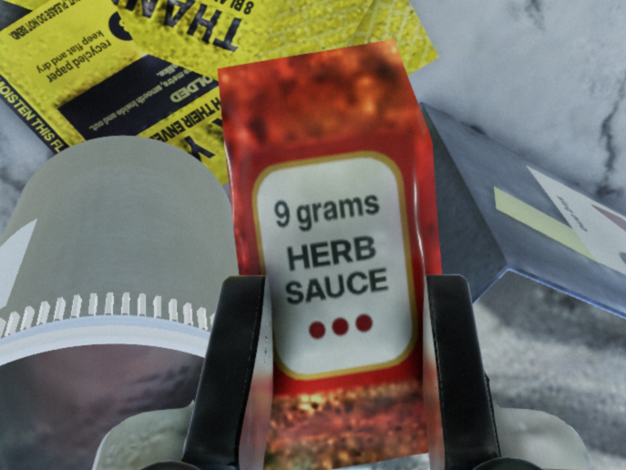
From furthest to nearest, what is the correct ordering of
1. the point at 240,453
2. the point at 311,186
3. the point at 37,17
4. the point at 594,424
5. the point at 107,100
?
the point at 594,424 > the point at 107,100 > the point at 37,17 > the point at 311,186 > the point at 240,453

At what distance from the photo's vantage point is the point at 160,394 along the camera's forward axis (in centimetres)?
32.3

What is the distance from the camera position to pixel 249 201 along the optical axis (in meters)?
0.141

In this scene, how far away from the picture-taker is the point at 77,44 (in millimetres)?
318

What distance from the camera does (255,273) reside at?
0.468ft

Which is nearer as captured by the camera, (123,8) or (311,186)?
(311,186)

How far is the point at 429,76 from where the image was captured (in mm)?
353

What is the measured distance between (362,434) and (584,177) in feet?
0.919

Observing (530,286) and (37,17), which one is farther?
(530,286)

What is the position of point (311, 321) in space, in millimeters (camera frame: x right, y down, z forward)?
(0, 14, 141)

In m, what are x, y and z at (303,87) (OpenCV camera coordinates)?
(-0.001, -0.024, 0.140)

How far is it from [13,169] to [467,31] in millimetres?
193

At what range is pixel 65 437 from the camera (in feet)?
0.992

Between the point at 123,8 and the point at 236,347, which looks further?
the point at 123,8

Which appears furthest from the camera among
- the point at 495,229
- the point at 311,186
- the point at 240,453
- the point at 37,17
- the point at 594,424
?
the point at 594,424

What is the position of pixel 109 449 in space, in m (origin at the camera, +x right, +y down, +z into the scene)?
(-0.026, 0.028, 0.113)

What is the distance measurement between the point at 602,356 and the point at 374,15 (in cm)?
17.7

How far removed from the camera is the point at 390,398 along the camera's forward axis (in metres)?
0.144

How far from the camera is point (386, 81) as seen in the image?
0.452 feet

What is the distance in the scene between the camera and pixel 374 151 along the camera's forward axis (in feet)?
0.449

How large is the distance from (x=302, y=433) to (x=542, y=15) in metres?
0.254

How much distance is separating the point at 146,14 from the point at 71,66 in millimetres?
36

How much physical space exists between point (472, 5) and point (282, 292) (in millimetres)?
233
